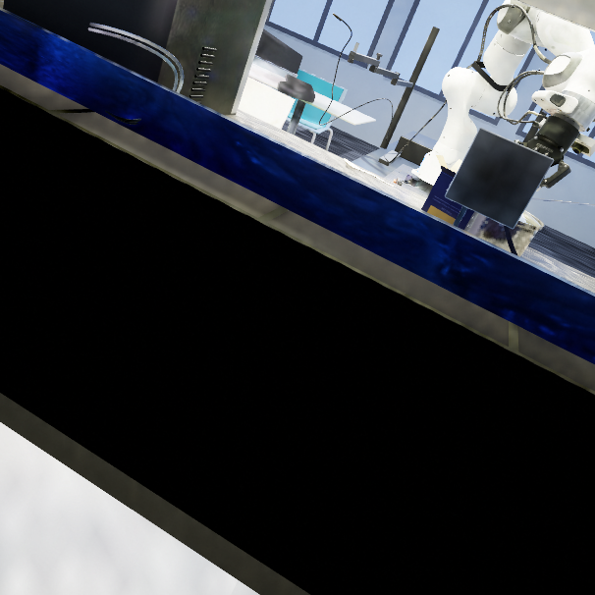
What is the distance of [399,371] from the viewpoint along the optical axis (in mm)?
951

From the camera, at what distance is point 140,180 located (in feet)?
3.310

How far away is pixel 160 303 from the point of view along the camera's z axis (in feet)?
3.585

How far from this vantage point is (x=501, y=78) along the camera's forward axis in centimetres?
163.0

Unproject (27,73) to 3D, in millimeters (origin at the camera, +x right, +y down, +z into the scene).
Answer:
(-534, -445, 1040)

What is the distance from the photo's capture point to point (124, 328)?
1151mm

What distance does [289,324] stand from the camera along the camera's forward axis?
39.37 inches

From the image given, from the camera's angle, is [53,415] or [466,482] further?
[53,415]

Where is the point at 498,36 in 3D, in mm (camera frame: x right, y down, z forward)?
(608, -789, 1559)

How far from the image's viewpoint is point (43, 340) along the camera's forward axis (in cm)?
125.2

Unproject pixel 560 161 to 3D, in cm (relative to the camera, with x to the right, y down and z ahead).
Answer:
(55.8, -28.9, 110.5)

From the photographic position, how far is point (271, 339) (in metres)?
1.025

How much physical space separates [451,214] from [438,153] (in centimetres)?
79.7

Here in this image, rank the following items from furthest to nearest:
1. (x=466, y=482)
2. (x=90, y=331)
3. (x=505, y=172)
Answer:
(x=90, y=331) → (x=466, y=482) → (x=505, y=172)

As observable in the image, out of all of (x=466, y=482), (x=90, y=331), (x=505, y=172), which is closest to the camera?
(x=505, y=172)

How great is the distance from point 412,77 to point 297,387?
177.9 centimetres

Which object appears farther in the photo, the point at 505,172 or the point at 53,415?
the point at 53,415

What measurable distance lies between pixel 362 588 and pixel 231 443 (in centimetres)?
41.6

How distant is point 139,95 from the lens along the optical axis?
0.969 m

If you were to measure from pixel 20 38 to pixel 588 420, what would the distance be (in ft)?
4.074

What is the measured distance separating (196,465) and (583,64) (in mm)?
1197

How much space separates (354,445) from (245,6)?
3.313ft

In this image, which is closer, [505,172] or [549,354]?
[505,172]
